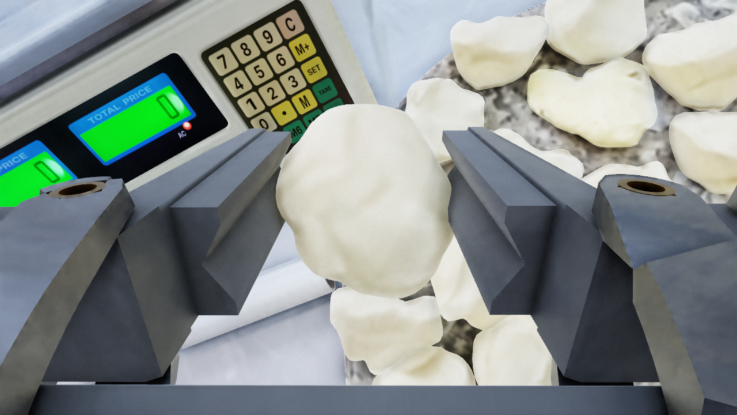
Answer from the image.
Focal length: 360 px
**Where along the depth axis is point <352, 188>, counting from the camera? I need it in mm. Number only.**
87

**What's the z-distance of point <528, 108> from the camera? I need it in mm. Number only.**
223

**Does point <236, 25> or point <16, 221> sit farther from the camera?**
point <236, 25>

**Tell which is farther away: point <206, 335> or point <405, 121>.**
point <206, 335>

